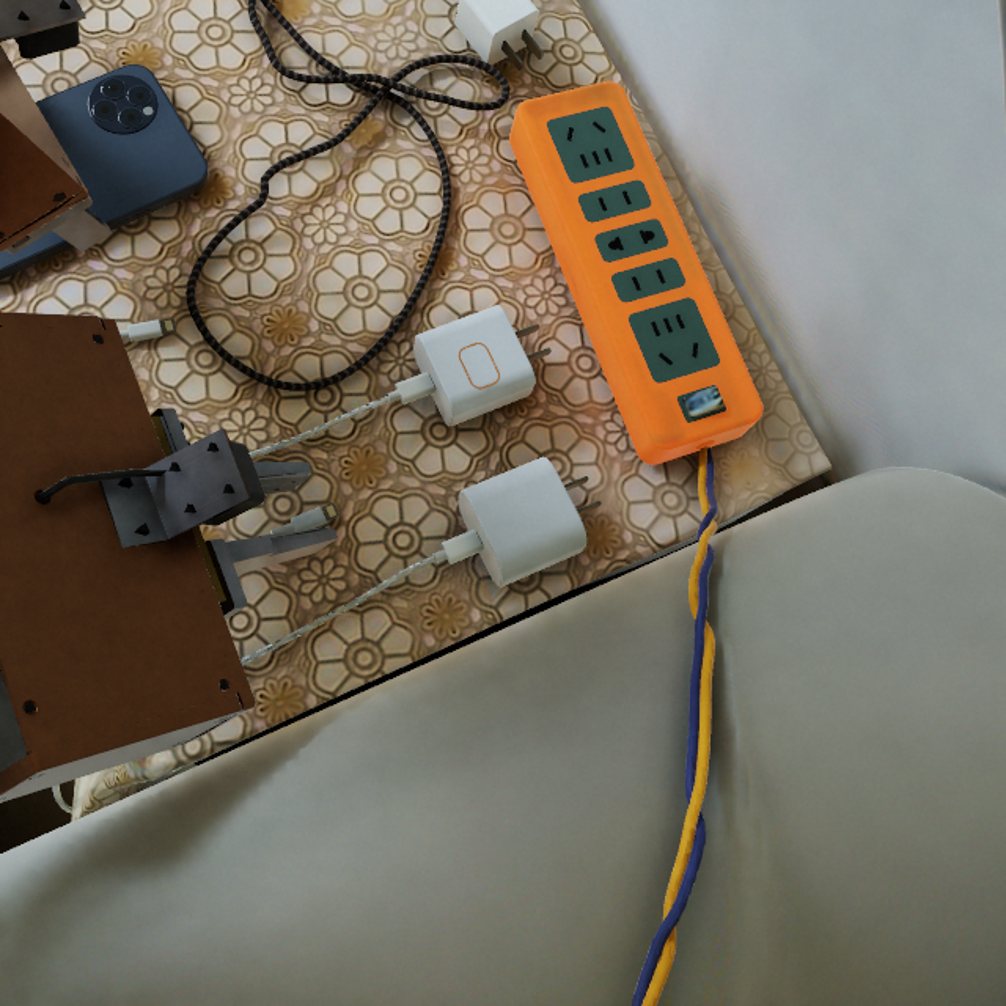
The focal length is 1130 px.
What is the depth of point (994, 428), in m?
0.465
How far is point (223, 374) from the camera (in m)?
0.516
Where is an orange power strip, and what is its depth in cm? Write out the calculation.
Location: (620, 205)
Endpoints: (561, 92), (707, 447)
Apparent size = √((707 - 561)² + (447 - 92)²) = 384 px
True size ≈ 18.9 cm
Depth = focal length · true size / apparent size = 1130 · 18.9 / 384 = 55.6 cm
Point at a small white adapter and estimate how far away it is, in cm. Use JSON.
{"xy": [492, 43], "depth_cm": 56.0}
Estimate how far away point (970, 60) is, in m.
0.401
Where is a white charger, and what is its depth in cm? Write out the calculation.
Location: (513, 521)
Endpoints: (434, 559), (570, 499)
Apparent size = √((570 - 434)² + (559 - 499)²) = 149 px
True size ≈ 6.4 cm
Depth = focal length · true size / apparent size = 1130 · 6.4 / 149 = 48.5 cm
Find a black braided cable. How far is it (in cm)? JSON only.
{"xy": [301, 156], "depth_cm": 53.6}
